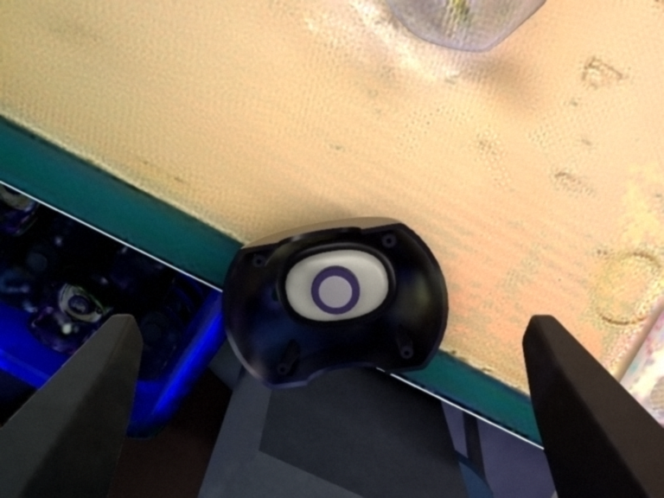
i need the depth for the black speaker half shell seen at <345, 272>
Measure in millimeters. Around 218 mm
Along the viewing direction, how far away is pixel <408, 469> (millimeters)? Around 326 mm
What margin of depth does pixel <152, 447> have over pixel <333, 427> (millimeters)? Around 508 mm
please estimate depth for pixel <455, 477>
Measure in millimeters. Around 343 mm
